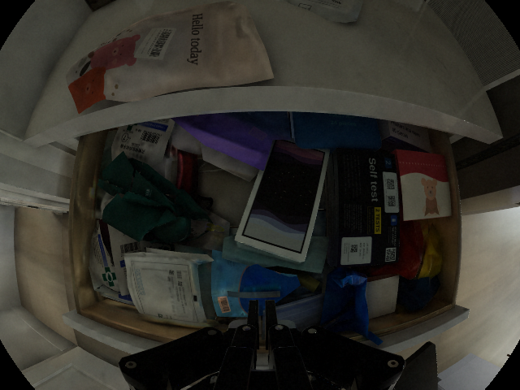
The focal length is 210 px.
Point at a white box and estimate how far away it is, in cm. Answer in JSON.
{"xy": [288, 201], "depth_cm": 27.8}
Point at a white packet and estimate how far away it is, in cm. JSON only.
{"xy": [180, 300], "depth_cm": 26.7}
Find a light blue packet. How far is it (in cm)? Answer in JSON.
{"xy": [229, 285], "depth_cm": 27.0}
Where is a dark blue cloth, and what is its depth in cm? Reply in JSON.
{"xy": [416, 296], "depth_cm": 25.9}
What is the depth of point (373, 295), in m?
0.278
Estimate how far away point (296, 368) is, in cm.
6.0
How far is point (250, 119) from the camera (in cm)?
29.0
